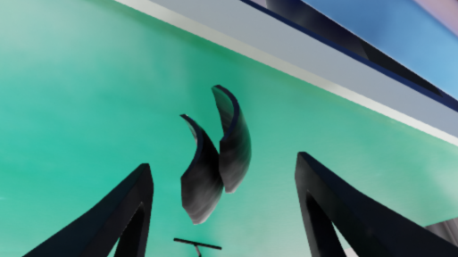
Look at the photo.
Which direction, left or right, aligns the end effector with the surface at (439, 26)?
right
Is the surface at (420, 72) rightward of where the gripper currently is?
yes
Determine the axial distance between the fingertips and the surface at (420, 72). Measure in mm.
18
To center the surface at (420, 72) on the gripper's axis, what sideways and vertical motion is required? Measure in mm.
79 to the right; 34 up
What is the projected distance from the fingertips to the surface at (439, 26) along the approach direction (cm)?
1.1
